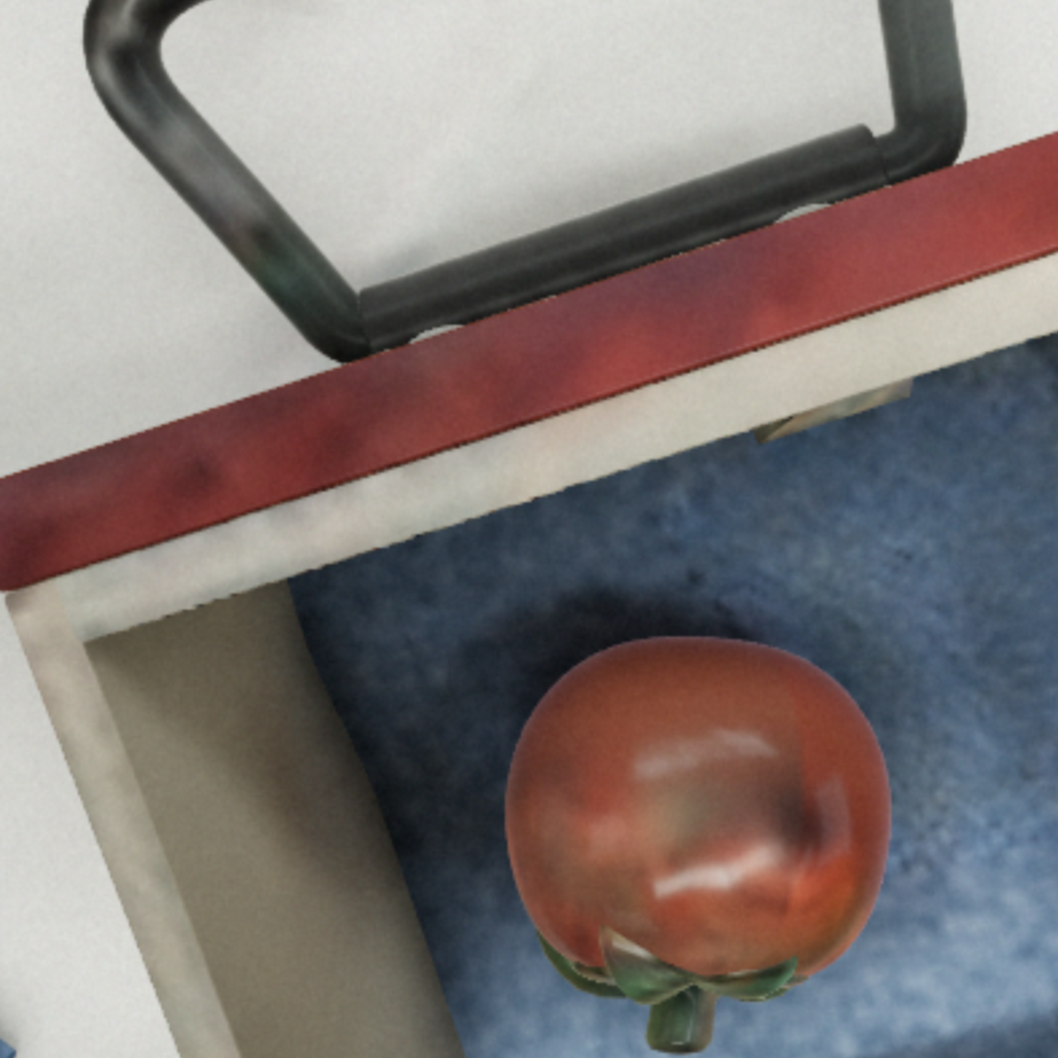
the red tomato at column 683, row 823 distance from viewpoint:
10 cm
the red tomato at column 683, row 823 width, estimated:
4 cm
